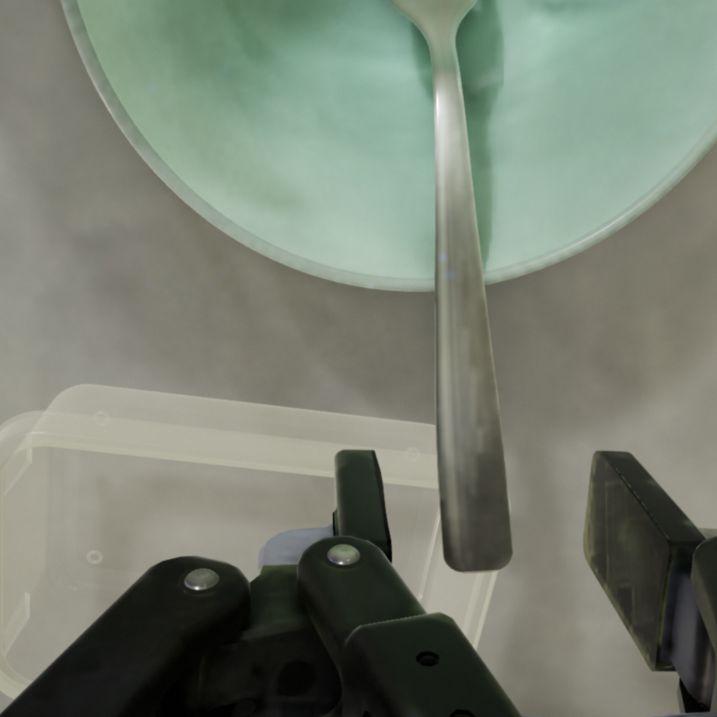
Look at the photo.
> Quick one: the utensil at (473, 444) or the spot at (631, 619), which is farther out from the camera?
The utensil at (473, 444)
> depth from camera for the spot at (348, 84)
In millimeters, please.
Roughly 245 mm
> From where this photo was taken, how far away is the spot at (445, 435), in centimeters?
Roughly 20.4 cm
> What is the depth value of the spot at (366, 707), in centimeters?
Roughly 9.3 cm
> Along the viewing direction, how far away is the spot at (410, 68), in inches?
Roughly 9.7 in
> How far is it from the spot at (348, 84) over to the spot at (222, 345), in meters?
Roughly 0.093 m
